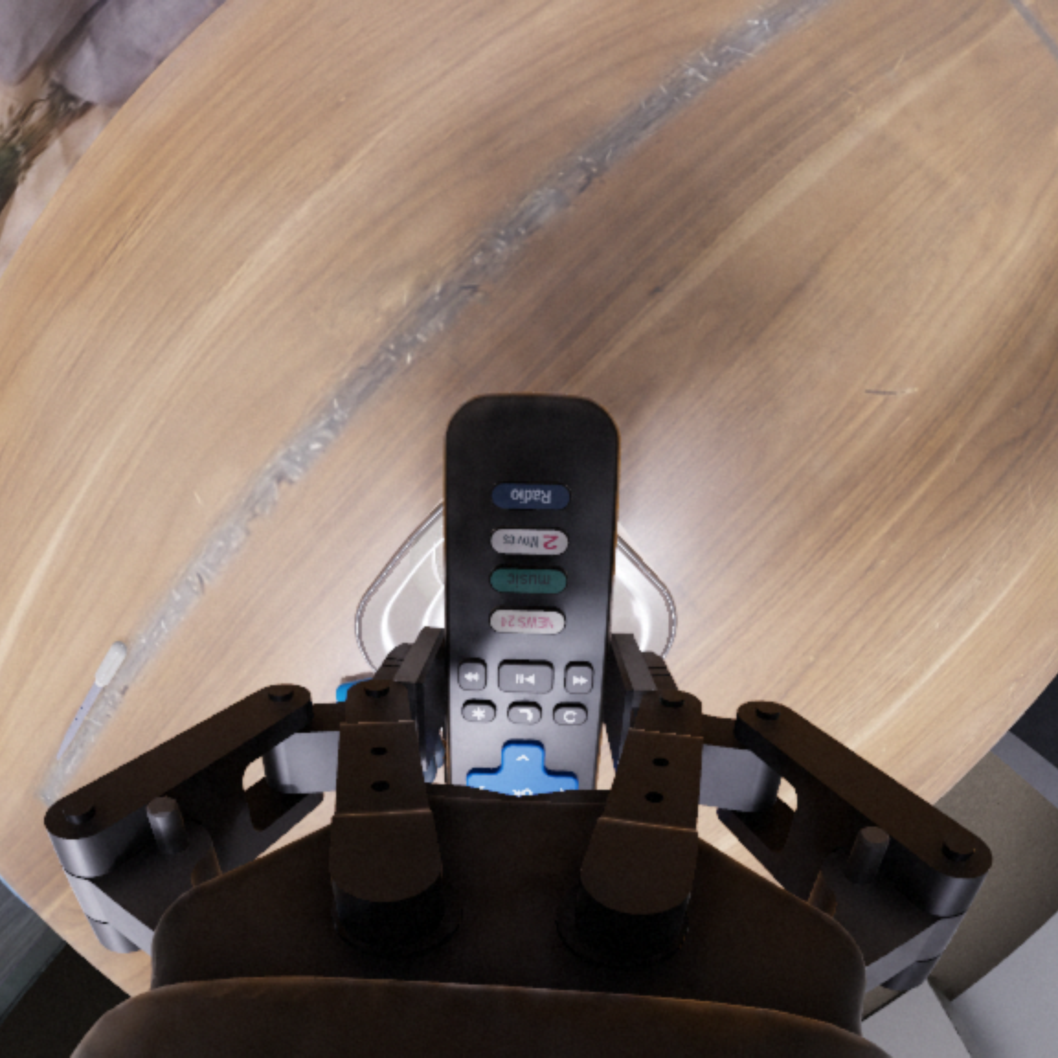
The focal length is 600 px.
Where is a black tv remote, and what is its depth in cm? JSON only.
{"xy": [529, 691], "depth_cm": 13.9}
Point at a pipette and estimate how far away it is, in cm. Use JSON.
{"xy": [114, 651], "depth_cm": 31.8}
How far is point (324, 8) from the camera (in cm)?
24.9
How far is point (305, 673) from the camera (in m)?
0.324
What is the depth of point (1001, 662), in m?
0.303
